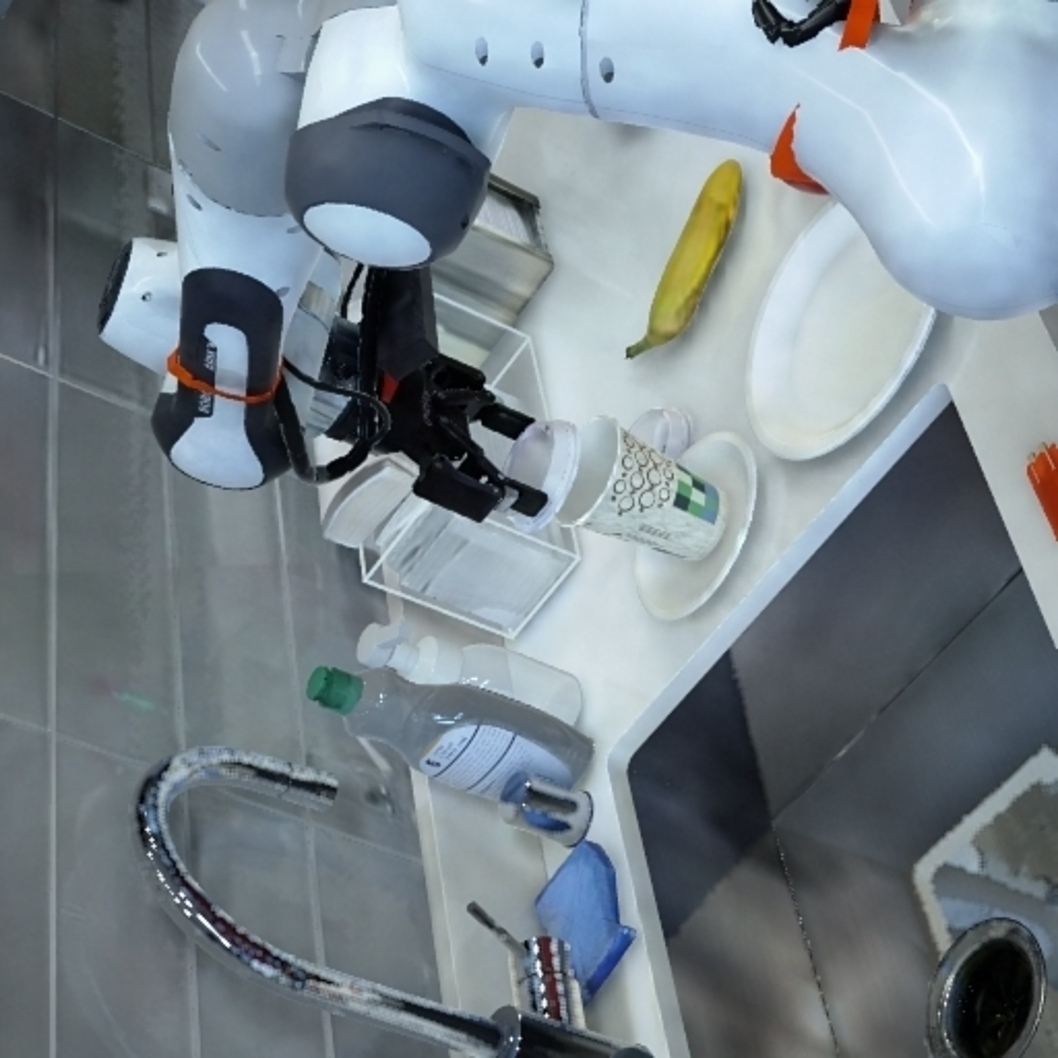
The blue sponge near (587,889) and the small white plate near (730,457): distance? Roughly is fine. Answer in a sentence.
Answer:
The distance from the blue sponge near (587,889) to the small white plate near (730,457) is 0.3 metres.
What's the camera's distance to the dish soap bottle near (519,738)? Roughly is fine. Answer in a sentence.
Answer:
The picture puts the dish soap bottle near (519,738) at a depth of 2.0 metres.
How far off is the small white plate near (730,457) from whoever took this picture? Roughly is fine. Answer in a sentence.
Answer:
In this image, the depth of the small white plate near (730,457) is roughly 2.0 metres.
